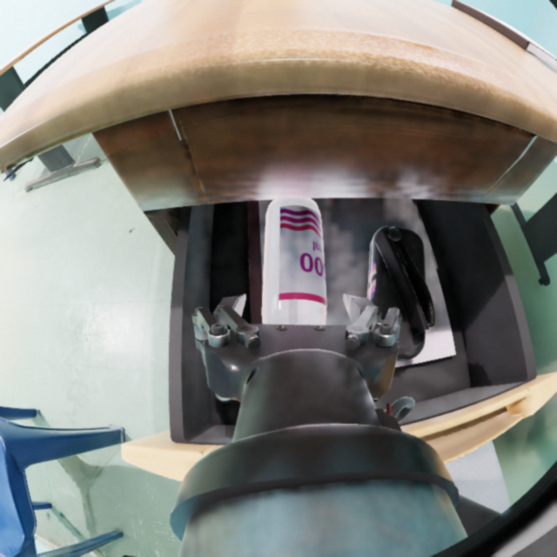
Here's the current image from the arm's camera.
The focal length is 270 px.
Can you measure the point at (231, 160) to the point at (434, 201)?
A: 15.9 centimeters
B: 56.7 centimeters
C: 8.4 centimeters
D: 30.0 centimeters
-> D: 30.0 centimeters
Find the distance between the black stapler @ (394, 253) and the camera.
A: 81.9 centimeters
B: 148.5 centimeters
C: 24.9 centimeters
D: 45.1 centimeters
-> C: 24.9 centimeters
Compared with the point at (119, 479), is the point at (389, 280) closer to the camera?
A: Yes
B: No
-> A: Yes
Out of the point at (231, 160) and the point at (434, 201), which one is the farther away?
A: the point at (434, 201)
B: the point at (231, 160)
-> A: the point at (434, 201)
